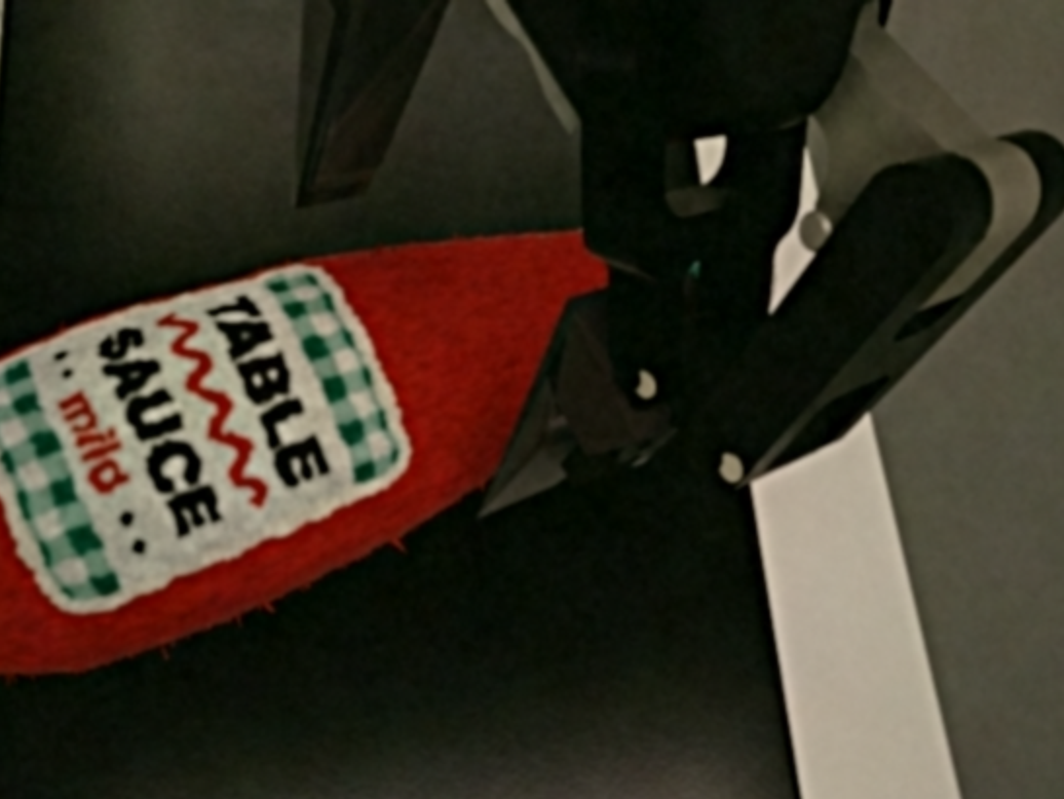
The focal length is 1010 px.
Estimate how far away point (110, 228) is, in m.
0.30
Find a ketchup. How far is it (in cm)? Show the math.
Position in the image: (361, 429)
Edge pixels: (201, 288), (291, 590)
Size in the image = √((291 − 201)² + (590 − 288)²) = 315 px
Real size ≈ 7.1 cm
Distance from the camera = focal length × real size / size in the image = 1010 × 7.1 / 315 = 22.8 cm
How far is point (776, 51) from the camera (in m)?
0.12
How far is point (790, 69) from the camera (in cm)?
11.9
